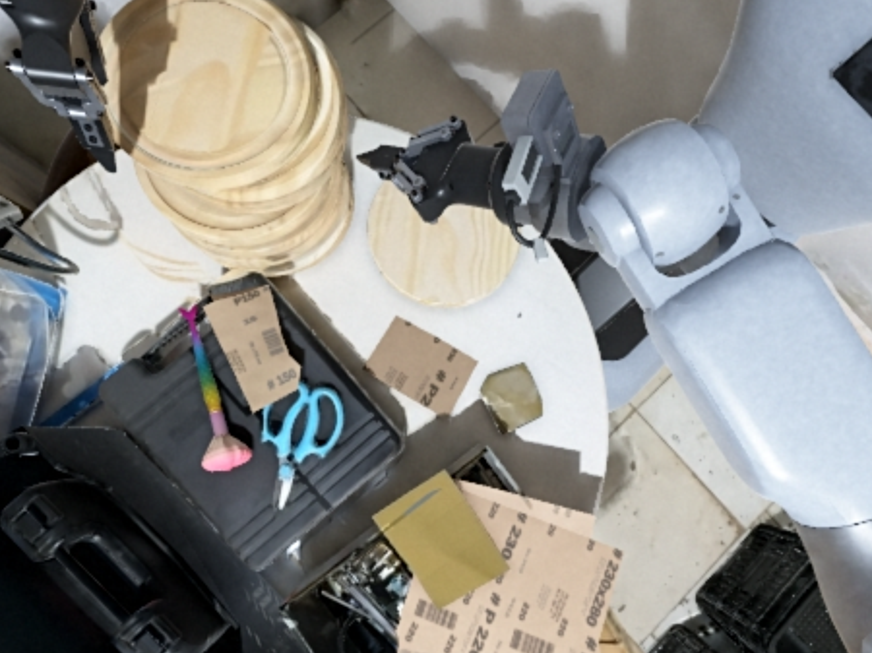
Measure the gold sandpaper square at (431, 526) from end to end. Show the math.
Physical size ~ 12.9 cm
Opposite edges: (408, 492), (474, 590)
Size in pixels = sqrt((474 - 408)**2 + (590 - 492)**2) = 118 px
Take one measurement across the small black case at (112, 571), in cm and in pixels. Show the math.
Physical size ~ 7.7 cm
Opposite edges: (91, 592), (150, 534)
Size in pixels = sqrt((150 - 91)**2 + (592 - 534)**2) = 83 px
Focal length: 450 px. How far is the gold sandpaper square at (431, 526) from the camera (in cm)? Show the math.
Distance from the camera = focal length * physical size / size in pixels = 450 * 12.9 / 118 = 49.2 cm
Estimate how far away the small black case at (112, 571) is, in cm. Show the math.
Distance from the camera = focal length * physical size / size in pixels = 450 * 7.7 / 83 = 41.7 cm
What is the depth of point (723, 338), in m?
0.286
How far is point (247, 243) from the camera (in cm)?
48.7
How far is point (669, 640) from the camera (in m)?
1.264
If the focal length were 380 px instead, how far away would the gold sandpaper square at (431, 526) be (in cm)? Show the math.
Distance from the camera = focal length * physical size / size in pixels = 380 * 12.9 / 118 = 41.5 cm
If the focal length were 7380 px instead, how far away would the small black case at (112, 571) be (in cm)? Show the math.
Distance from the camera = focal length * physical size / size in pixels = 7380 * 7.7 / 83 = 684.7 cm
